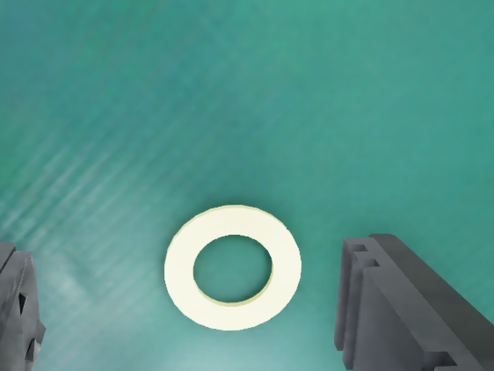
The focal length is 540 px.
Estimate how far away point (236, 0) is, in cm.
8.1
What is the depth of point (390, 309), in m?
0.06
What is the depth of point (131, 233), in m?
0.09
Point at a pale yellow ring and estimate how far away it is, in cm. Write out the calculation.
Location: (267, 309)
Edge pixels: (164, 272), (301, 262)
Span in pixels = sqrt((301 - 164)^2 + (272 - 262)^2) = 137 px
Physical span ≈ 2.4 cm
Depth = focal length * physical span / span in pixels = 540 * 2.4 / 137 = 9.5 cm
